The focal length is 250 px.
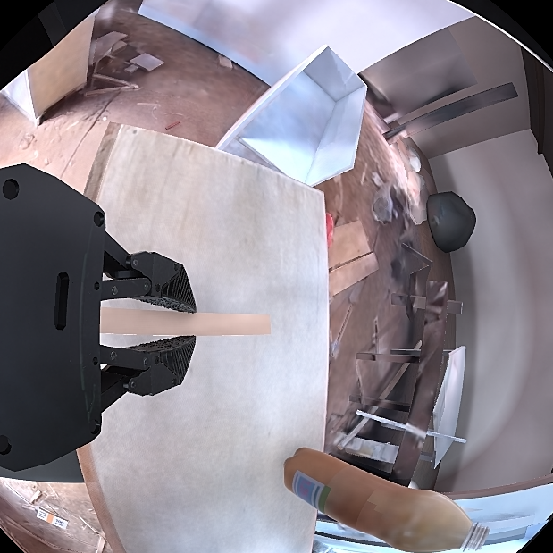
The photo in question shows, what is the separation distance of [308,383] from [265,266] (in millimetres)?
195

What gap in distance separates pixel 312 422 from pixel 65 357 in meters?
0.398

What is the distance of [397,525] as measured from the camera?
13.9cm

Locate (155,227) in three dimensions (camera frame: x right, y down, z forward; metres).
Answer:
(-0.140, -0.058, 0.261)

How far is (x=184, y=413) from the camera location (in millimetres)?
247

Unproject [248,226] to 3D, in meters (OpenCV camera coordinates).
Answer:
(-0.038, -0.070, 0.342)

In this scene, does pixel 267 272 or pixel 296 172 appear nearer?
pixel 267 272

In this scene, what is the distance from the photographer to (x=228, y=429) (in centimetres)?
27.5

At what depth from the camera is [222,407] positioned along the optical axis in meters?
0.277

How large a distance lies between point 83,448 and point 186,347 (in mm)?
196

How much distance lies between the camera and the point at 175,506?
205 mm

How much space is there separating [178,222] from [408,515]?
420mm

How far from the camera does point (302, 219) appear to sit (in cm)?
40.9

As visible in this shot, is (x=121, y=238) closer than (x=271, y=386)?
Yes

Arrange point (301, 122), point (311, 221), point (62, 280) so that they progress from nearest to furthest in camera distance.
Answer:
point (62, 280) < point (311, 221) < point (301, 122)

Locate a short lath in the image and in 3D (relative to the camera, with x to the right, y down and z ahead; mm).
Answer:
[165, 325], at (-86, 37, 177)

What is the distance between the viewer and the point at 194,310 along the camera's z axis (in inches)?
7.26

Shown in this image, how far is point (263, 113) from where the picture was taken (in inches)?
36.62
